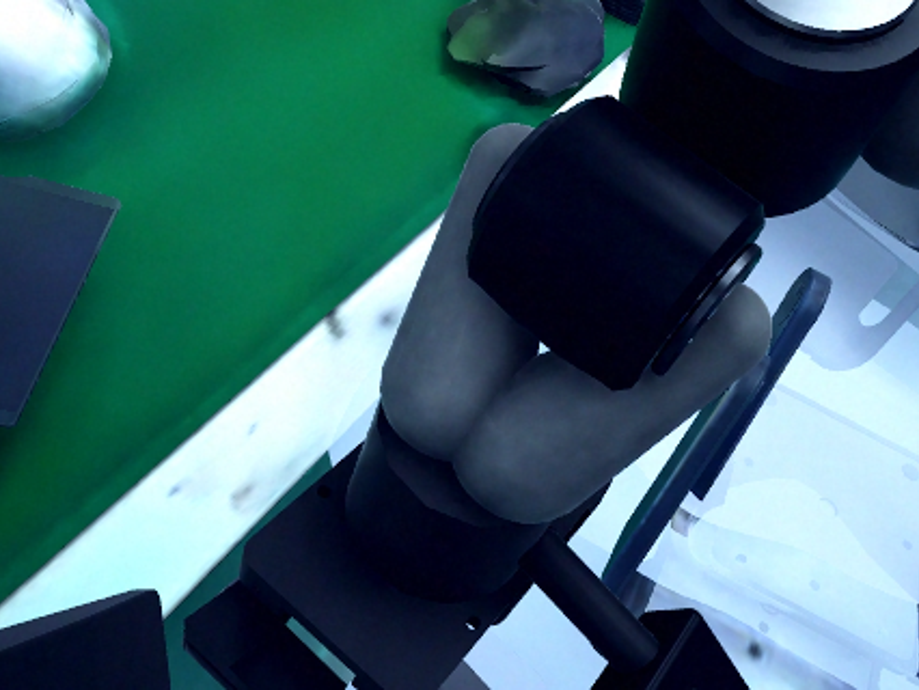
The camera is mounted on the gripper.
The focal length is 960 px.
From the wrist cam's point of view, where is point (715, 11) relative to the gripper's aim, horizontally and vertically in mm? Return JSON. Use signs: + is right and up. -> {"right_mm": 36, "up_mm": 73}
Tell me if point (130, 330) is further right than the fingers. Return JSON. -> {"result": false}
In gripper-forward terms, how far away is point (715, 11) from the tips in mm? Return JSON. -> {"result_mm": 113}
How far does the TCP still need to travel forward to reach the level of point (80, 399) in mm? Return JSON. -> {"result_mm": 338}
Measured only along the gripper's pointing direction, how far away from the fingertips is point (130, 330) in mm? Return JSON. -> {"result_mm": 377}
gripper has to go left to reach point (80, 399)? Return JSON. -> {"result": true}
